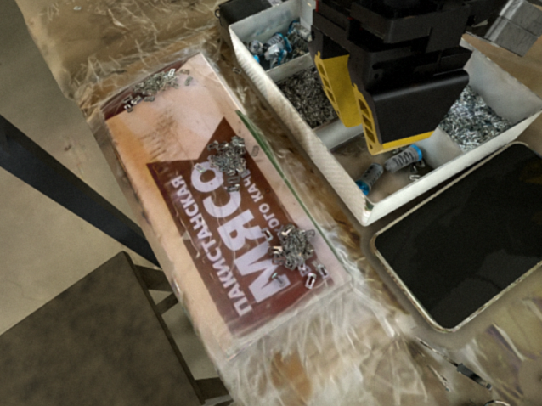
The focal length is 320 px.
Can you tell how far the flat printed rectangle at (211, 265) is from the camera? Round it. Reply in plain English.
Answer: I'd say 0.28 m.
What's the distance from my viewpoint to the black rounded rectangular block at (430, 248)? Round it. Reply in plain English.
Answer: Looks like 0.26 m.
For this image, determine the depth of the spot at pixel (127, 327). Round it. Reply in plain English.
Answer: Depth: 0.60 m.
